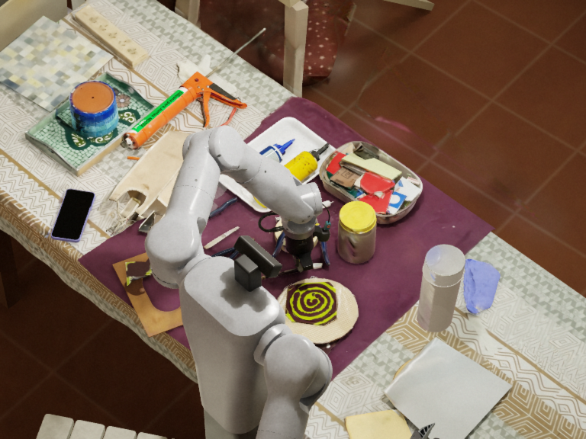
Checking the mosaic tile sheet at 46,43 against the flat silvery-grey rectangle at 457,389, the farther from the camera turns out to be the mosaic tile sheet.
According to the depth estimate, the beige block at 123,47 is 4.85 meters from the camera.
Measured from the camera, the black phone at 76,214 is 4.50 meters away.
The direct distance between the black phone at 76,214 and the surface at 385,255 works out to 0.78 meters.
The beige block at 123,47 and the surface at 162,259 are 1.25 meters apart.
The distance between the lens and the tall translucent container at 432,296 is 4.18 meters.
